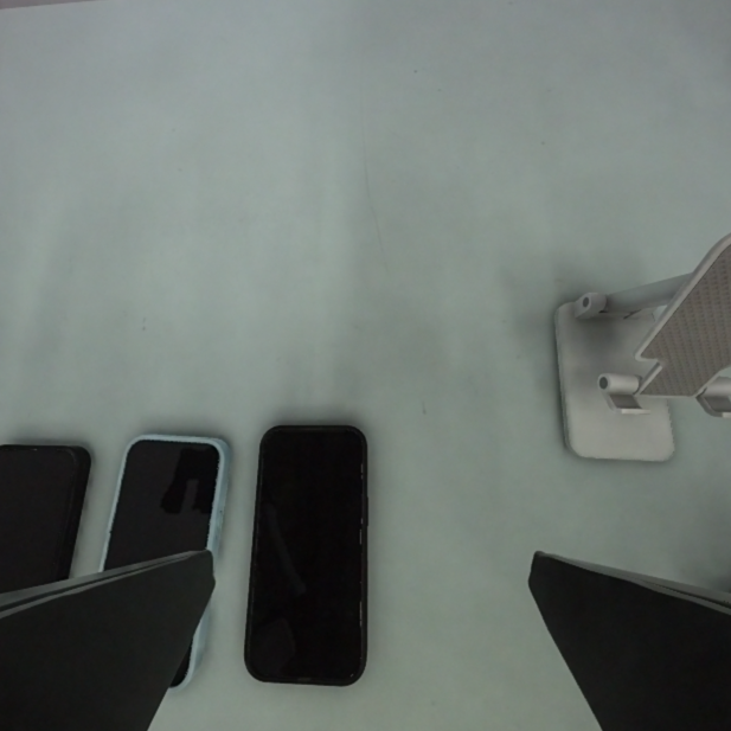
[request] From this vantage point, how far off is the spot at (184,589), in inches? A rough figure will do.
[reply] I'd estimate 3 in.
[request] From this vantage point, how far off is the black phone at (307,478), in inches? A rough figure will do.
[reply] I'd estimate 8 in.
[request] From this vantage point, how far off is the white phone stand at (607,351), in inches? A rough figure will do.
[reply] I'd estimate 9 in.
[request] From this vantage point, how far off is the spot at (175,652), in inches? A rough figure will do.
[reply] I'd estimate 3 in.
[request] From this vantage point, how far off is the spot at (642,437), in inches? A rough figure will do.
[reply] I'd estimate 8 in.
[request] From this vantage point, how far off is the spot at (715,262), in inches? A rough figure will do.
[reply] I'd estimate 5 in.
